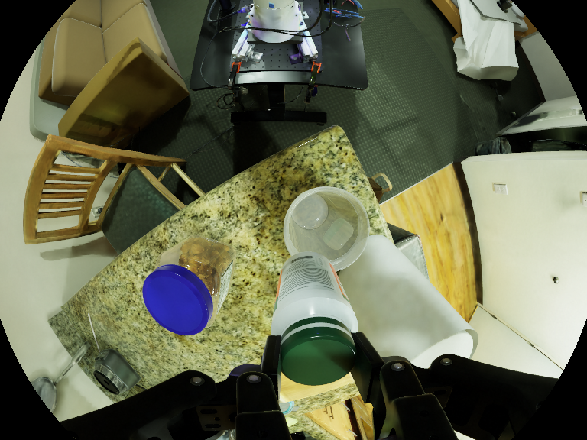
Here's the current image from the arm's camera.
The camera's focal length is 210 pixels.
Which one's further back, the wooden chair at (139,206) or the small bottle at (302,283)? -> the wooden chair
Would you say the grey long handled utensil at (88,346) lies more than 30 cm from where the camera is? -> yes
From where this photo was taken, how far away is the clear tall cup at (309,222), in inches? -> 16.5 in
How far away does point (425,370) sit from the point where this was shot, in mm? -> 56 mm
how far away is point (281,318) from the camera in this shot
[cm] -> 10.4 cm
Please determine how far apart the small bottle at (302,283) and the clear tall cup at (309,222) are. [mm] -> 300 mm
